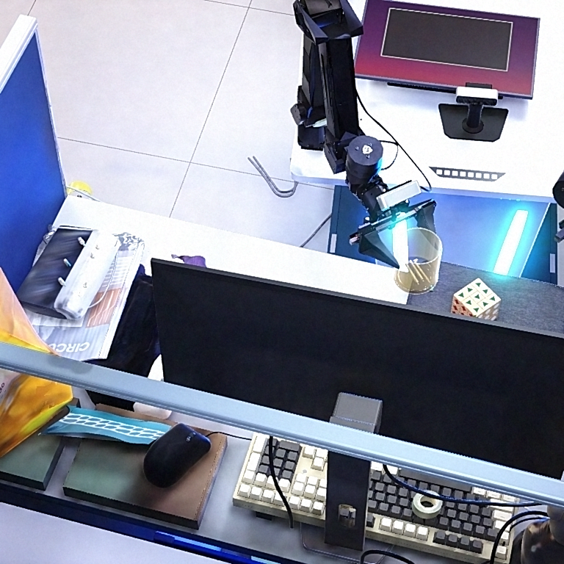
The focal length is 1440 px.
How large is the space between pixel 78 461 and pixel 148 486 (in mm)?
125

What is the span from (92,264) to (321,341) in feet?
2.132

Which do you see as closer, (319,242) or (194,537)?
(194,537)

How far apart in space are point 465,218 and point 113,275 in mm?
846

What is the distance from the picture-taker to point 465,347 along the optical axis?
1923 millimetres

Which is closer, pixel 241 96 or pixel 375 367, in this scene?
pixel 375 367

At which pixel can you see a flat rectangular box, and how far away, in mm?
(103,460), 2332 mm

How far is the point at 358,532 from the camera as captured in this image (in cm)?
221.2

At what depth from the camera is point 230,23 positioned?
13.239 ft

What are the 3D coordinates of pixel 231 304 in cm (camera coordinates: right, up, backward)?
(-6.9, -3.1, -196.7)

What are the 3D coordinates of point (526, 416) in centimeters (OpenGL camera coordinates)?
(33.9, -18.7, -200.1)

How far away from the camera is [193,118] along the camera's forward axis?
382.2cm

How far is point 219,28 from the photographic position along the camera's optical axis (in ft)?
13.204

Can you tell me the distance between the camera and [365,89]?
286.1cm

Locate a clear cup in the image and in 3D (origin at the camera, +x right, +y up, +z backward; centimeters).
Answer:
(420, 250), at (23.7, 5.4, -247.6)

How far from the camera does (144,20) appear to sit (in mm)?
4044

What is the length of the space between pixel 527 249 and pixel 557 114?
36.8 centimetres

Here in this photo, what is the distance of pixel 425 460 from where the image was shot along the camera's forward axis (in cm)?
185.9

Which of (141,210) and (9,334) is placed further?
(141,210)
